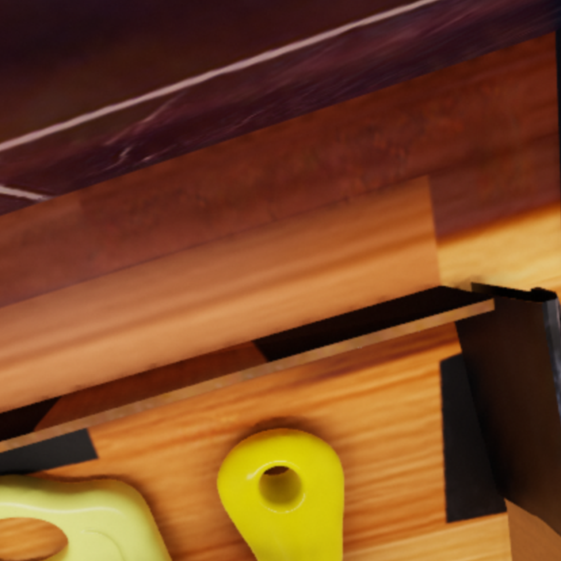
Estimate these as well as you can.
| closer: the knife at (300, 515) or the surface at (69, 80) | The surface at (69, 80) |
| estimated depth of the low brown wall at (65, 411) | 8.7 cm |
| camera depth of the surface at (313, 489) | 10.1 cm |
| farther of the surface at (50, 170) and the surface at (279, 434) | The surface at (279, 434) |
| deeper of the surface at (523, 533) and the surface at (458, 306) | The surface at (523, 533) |
